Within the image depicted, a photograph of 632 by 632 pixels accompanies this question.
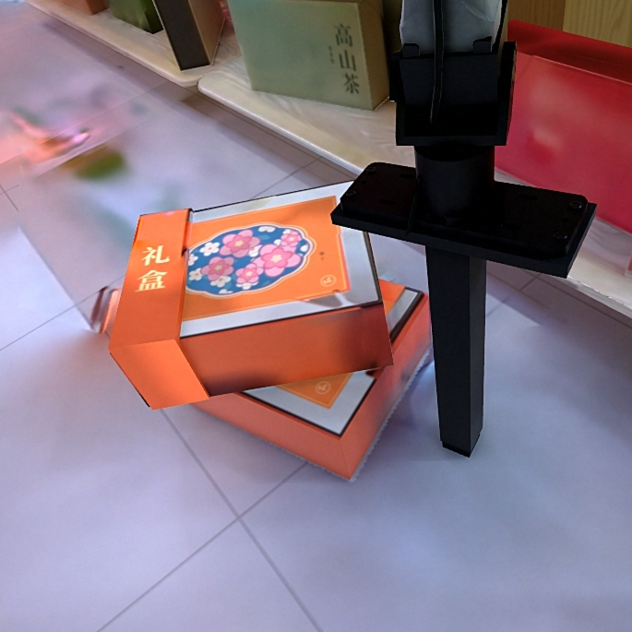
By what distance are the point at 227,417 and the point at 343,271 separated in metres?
0.301

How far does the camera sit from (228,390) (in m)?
0.759

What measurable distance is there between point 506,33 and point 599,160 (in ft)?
1.472

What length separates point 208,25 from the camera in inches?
61.16

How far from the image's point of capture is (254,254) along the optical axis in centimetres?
77.1

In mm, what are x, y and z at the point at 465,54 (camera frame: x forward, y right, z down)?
(378, 99, -174)

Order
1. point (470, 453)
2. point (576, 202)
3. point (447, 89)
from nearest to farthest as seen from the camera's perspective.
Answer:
point (447, 89) → point (576, 202) → point (470, 453)

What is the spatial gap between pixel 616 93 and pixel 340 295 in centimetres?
42.6

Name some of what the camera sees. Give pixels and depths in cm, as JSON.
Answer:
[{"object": "orange box", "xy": [202, 290], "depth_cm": 74.1}, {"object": "pale green box", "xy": [344, 48], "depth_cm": 111.8}]

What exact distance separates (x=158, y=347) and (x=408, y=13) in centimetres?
46.1

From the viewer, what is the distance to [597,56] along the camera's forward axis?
74.2 centimetres

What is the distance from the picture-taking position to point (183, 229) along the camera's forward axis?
0.825m

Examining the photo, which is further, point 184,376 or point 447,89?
point 184,376

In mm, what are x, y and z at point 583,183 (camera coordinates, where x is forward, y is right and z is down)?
(826, 389, -193)

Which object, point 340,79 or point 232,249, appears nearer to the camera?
point 232,249

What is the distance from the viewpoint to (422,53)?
0.389 meters

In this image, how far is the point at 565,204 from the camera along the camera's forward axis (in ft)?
1.492

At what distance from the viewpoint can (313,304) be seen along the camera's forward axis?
0.685 m
